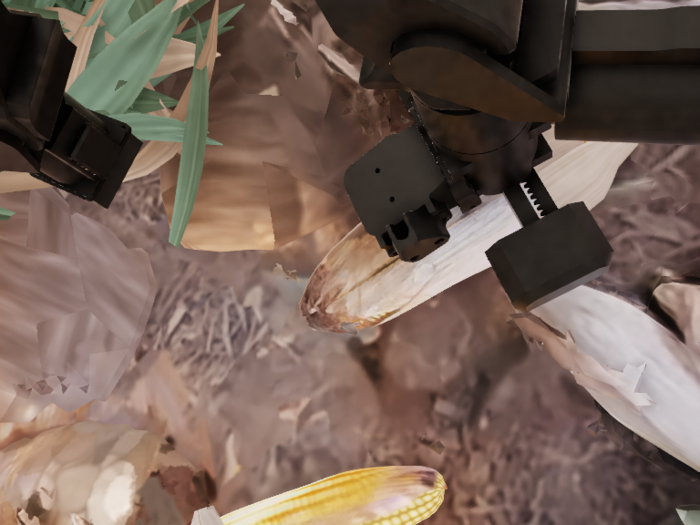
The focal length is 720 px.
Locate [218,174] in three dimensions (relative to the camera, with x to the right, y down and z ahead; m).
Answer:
(-0.117, -0.078, 0.634)

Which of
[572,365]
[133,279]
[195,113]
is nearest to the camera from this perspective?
[572,365]

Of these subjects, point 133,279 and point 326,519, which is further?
point 133,279

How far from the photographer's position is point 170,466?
22.06 inches

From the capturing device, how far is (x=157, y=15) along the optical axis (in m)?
0.635

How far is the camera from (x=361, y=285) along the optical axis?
507mm

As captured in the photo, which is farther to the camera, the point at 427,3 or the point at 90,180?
the point at 90,180

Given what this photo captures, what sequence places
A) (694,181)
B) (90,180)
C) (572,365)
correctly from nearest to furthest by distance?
1. (572,365)
2. (694,181)
3. (90,180)

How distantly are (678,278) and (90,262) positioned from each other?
19.25 inches

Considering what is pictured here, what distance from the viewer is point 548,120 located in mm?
289

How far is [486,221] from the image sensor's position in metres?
0.480

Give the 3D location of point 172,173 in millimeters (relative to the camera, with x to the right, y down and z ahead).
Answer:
(-164, -82, 663)

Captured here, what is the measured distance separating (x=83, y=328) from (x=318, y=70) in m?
0.304

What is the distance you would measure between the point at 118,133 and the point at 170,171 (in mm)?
130

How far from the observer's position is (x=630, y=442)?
0.464 metres

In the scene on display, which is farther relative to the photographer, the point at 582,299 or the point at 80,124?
the point at 80,124

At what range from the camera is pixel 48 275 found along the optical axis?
64.4cm

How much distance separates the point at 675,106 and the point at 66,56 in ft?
1.144

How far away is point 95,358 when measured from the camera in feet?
2.038

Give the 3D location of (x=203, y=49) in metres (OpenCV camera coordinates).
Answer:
(-0.121, -0.176, 0.593)

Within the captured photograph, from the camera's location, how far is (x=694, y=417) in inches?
15.88

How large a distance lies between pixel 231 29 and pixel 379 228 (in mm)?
323

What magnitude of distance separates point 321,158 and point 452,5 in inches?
14.47
